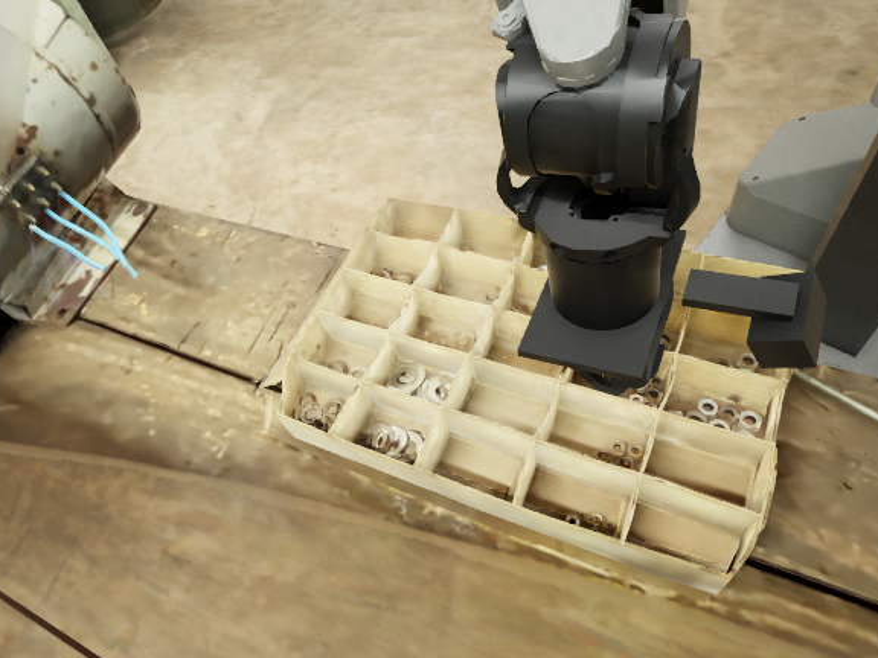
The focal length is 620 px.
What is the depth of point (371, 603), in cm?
39.2
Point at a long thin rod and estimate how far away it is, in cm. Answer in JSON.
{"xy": [875, 416], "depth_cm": 38.9}
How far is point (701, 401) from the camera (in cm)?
41.3
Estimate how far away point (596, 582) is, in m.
0.373
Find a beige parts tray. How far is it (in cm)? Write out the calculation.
Pixel: (515, 424)
Edges: (288, 345), (777, 435)
Span in the image = √((777 - 288)² + (435 - 345)²) = 497 px
Real span ≈ 34.0 cm
Depth = focal length · real span / span in the image = 620 · 34.0 / 497 = 42.4 cm
